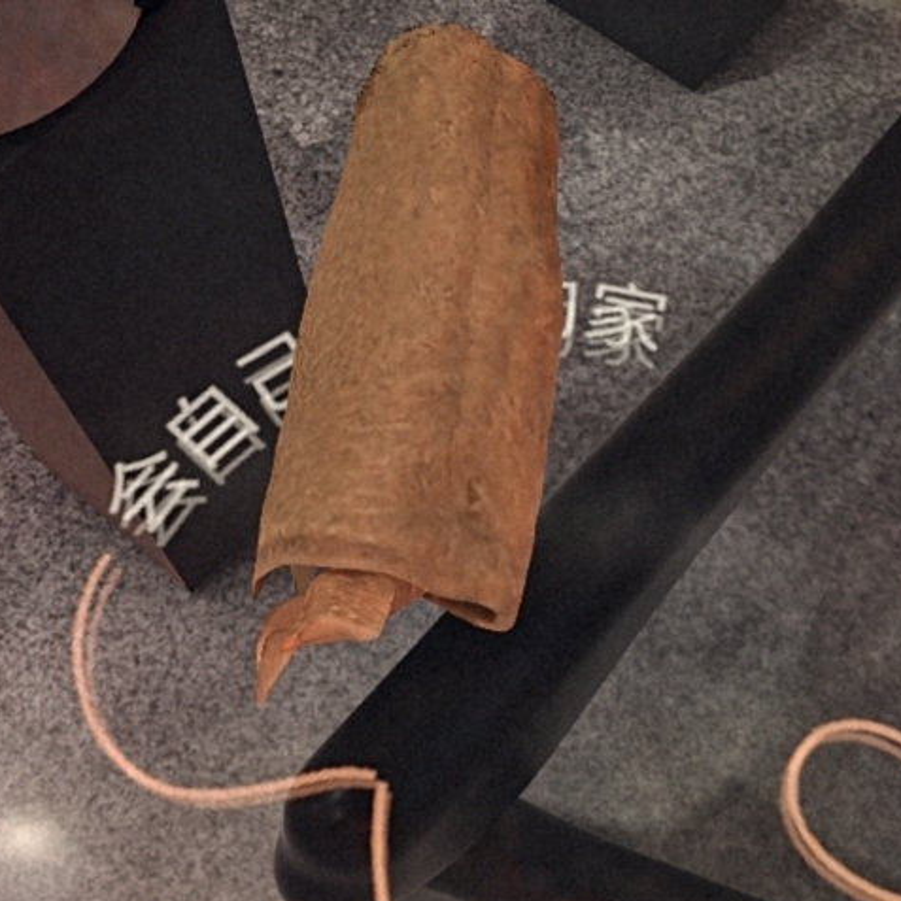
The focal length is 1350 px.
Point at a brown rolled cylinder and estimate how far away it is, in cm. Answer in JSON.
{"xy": [473, 271], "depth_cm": 38.8}
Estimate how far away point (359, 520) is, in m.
0.368
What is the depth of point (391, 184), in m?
0.399
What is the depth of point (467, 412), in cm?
38.0
